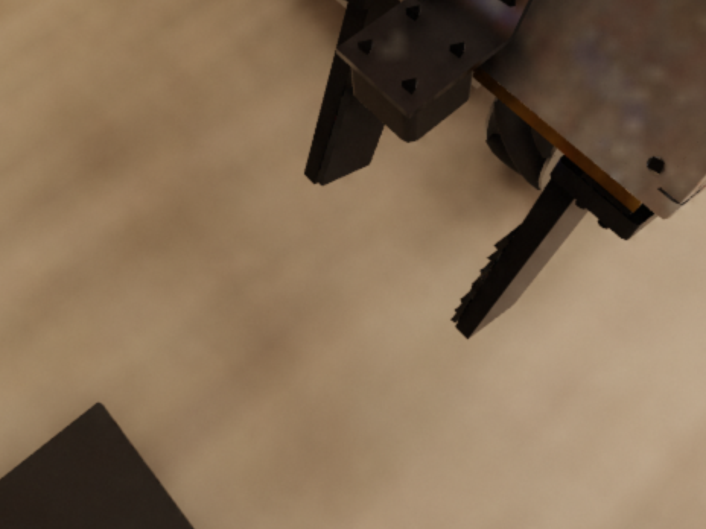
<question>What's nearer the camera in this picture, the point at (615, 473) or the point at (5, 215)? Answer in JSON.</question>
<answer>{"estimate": "point at (615, 473)"}</answer>
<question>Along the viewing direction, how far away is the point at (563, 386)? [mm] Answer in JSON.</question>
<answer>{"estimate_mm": 685}</answer>
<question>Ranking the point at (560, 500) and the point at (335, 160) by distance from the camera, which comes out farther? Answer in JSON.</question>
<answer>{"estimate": "point at (560, 500)"}</answer>
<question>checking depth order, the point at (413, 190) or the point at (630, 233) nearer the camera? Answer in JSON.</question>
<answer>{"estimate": "point at (630, 233)"}</answer>
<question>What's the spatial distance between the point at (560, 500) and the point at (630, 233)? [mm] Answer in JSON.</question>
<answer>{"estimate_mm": 525}</answer>
